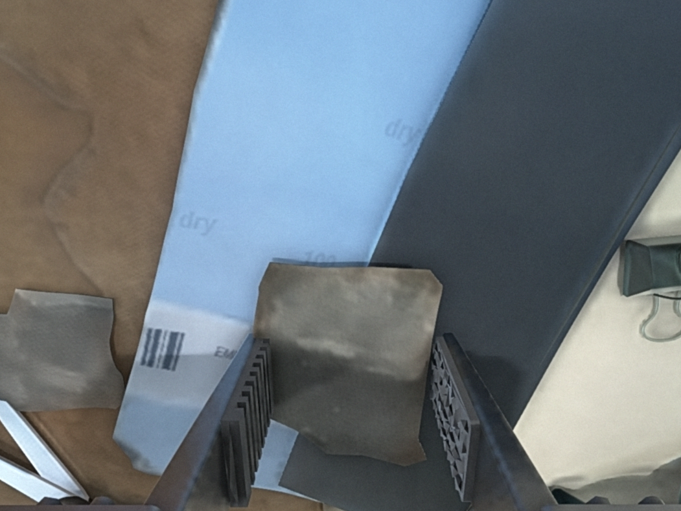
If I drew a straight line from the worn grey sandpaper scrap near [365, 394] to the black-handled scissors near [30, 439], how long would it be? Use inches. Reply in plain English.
distance from the worn grey sandpaper scrap near [365, 394] to the black-handled scissors near [30, 439] is roughly 5.4 inches
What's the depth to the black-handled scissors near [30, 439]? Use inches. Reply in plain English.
The camera sees the black-handled scissors near [30, 439] at a depth of 6.4 inches.
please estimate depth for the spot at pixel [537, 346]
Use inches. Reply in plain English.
The camera sees the spot at pixel [537, 346] at a depth of 5.8 inches.
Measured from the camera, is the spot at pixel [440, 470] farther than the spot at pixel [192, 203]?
Yes
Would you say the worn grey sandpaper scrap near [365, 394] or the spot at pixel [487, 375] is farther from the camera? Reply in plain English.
Between the worn grey sandpaper scrap near [365, 394] and the spot at pixel [487, 375], the object deeper in the scene is the spot at pixel [487, 375].
